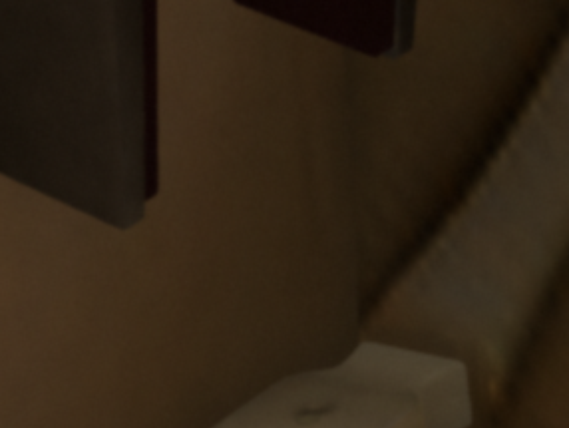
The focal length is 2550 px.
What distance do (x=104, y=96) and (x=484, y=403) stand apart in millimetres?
146

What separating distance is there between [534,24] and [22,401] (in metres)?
0.093

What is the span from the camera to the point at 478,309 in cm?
39.7

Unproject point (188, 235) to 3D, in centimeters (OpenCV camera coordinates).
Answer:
(-1.4, 0.3, 38.1)

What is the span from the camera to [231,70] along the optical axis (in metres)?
0.382

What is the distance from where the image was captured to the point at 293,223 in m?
0.398

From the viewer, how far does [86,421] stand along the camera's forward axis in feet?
1.222

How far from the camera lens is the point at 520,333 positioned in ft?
1.291

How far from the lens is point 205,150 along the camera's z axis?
0.381 m

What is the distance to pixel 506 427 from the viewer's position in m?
0.400

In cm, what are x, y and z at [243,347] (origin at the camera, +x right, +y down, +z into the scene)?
(-0.6, 2.1, 39.5)

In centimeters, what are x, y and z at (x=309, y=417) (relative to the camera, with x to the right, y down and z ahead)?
(0.4, 3.1, 38.5)

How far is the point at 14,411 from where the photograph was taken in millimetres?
362

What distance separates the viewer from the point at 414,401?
386 mm
